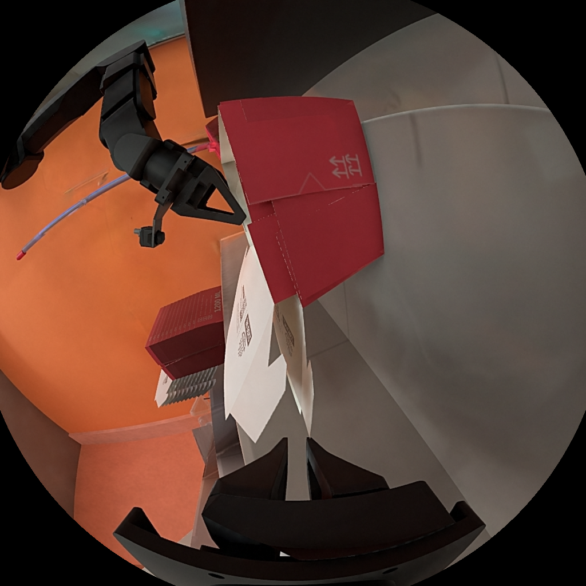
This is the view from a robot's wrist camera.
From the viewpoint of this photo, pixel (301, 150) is 96 millimeters away.
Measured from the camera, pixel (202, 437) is 614 millimeters away.
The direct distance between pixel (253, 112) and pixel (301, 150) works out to 32 millimeters.
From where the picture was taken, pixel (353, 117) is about 96 millimeters away.
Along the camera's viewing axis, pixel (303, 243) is 117 millimeters out.
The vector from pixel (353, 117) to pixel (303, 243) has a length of 85 millimeters.
